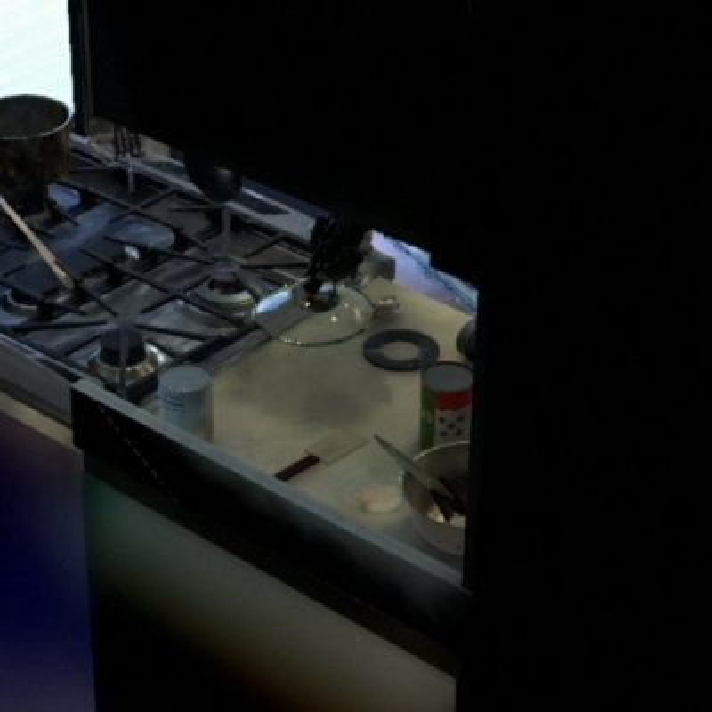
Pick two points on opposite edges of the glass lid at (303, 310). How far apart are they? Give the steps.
True size ≈ 17.6 cm
Edge pixels: (256, 303), (373, 321)
Apparent size = √((373 − 256)² + (321 − 303)²) = 118 px
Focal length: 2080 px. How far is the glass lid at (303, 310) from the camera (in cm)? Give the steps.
Distance from the camera = focal length × true size / apparent size = 2080 × 17.6 / 118 = 310.2 cm
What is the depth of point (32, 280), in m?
3.302
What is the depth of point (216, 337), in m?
3.070
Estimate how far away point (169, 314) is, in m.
3.272
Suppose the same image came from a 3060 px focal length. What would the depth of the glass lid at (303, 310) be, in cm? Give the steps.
Distance from the camera = focal length × true size / apparent size = 3060 × 17.6 / 118 = 456.4 cm
